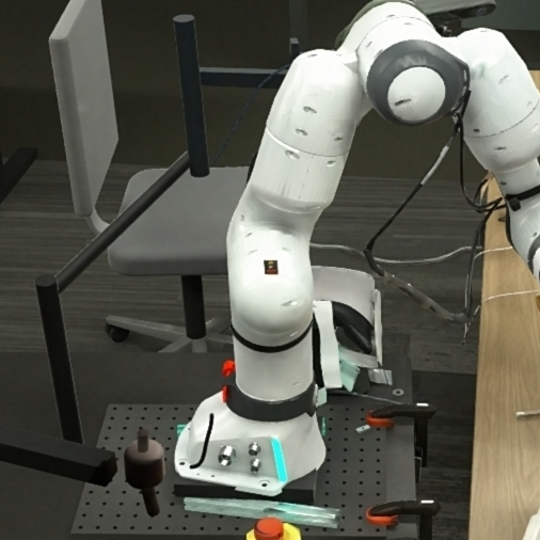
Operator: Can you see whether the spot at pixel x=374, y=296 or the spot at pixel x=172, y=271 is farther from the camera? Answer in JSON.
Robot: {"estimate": "spot at pixel x=172, y=271"}
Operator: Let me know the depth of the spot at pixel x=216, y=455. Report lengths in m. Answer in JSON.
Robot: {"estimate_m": 1.80}
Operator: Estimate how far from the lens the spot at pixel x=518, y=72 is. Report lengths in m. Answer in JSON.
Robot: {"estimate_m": 1.53}
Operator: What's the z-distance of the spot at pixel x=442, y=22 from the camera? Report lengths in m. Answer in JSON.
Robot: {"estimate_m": 1.98}
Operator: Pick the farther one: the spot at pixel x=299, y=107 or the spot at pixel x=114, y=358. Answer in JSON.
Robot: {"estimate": "spot at pixel x=114, y=358"}
